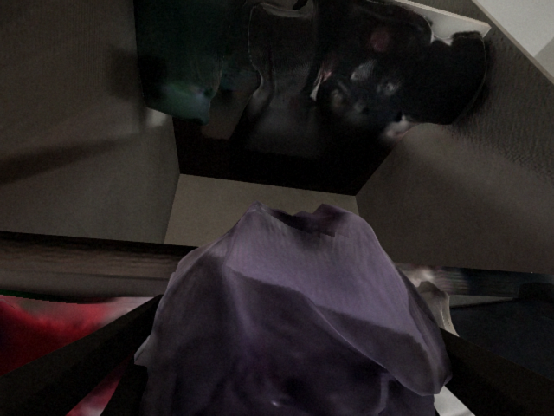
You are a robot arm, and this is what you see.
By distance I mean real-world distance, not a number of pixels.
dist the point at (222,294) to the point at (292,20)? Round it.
14in.
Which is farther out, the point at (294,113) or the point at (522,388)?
The point at (294,113).
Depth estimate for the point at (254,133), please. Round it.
18in.
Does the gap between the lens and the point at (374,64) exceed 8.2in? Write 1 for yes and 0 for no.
1
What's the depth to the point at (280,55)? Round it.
14in.
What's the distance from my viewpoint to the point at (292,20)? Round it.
13in.
